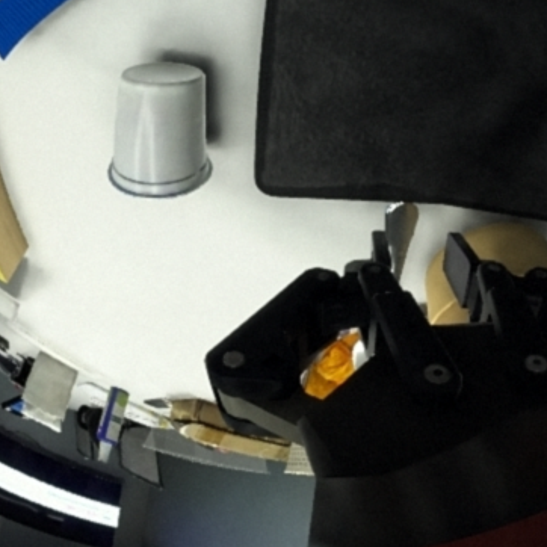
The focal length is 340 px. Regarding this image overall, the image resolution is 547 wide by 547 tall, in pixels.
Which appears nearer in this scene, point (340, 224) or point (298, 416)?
point (298, 416)

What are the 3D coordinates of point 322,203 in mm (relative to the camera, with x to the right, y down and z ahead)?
(27, -39, 182)

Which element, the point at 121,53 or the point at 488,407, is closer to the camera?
the point at 488,407

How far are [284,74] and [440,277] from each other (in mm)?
141

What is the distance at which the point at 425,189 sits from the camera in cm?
15.7

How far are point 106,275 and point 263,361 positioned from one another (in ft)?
0.88

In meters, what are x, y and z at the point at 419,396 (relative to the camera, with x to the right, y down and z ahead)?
(0.029, 0.027, 0.064)

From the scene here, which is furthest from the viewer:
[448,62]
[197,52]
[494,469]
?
[197,52]

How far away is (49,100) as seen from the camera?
0.15 meters

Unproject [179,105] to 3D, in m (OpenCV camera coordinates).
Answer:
(-0.038, -0.060, 0.113)

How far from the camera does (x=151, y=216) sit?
0.715ft

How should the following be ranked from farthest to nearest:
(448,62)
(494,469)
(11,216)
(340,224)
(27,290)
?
(27,290) → (11,216) → (340,224) → (448,62) → (494,469)

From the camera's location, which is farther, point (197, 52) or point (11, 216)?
point (11, 216)

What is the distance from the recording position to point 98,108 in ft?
0.51

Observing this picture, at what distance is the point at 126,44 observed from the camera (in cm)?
12.4

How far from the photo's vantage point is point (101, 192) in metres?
0.21

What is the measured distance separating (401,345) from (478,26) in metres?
0.12

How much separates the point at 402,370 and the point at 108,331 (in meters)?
0.44

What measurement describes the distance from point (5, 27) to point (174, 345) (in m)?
0.36

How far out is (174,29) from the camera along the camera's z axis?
116mm

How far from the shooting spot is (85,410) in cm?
145.6

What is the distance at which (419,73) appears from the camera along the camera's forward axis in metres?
0.11
